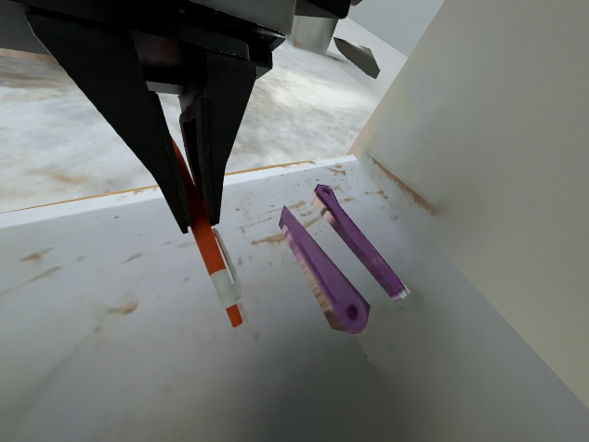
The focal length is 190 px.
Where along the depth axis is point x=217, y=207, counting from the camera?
109 millimeters
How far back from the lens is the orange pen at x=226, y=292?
96 millimeters
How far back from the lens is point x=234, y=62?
75 millimeters
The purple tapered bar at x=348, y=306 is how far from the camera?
135 millimeters
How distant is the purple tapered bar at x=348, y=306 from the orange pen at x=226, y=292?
87 millimeters
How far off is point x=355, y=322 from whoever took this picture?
130 millimeters
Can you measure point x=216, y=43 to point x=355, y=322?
164 millimeters
